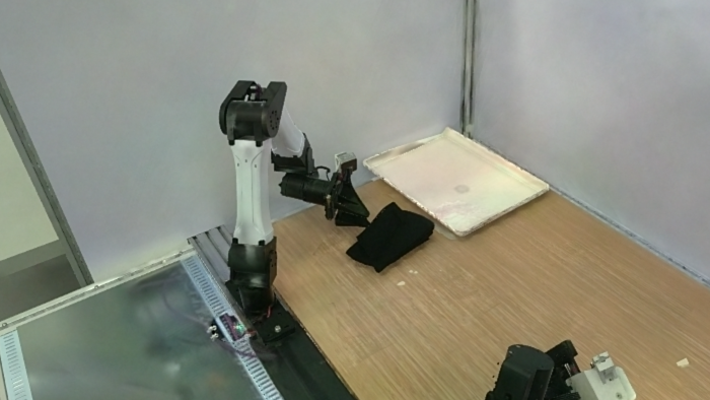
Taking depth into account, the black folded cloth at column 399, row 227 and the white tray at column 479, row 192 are 0.3 meters apart.
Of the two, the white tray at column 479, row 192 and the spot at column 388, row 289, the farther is the white tray at column 479, row 192.
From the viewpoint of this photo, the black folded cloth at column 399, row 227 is 1.4 meters away.
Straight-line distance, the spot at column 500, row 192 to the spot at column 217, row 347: 0.8 meters.
